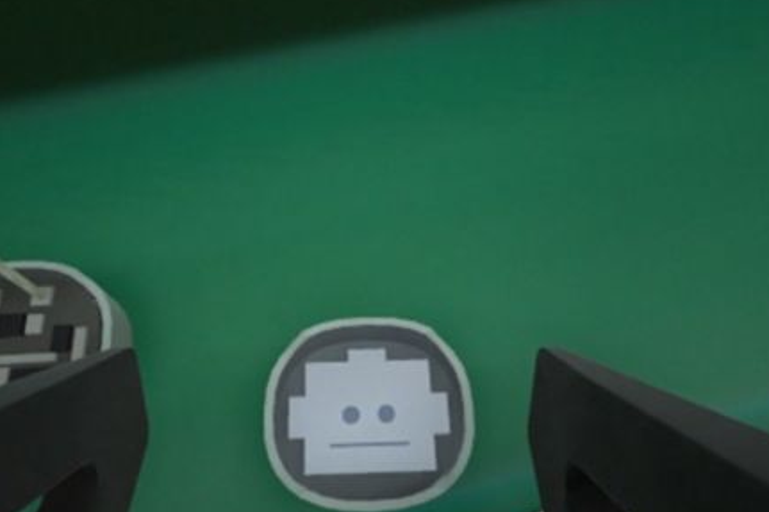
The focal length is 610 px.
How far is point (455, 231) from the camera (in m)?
0.11
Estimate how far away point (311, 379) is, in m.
0.09
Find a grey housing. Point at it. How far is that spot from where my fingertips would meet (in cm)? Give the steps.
Where the fingertips would meet: pixel (337, 390), depth ≈ 7.9 cm
Grey housing: pixel (398, 439), depth ≈ 8.5 cm
Ahead = object depth - fingertip depth = 8.5 - 7.9 = 0.6 cm
Right of the fingertips ≈ 0.8 cm
Down from the fingertips ≈ 0.8 cm
Straight-line distance = √(ahead² + right² + down²) = √(0.6² + 0.8² + 0.8²) = 1.3 cm
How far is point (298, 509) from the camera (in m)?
0.09
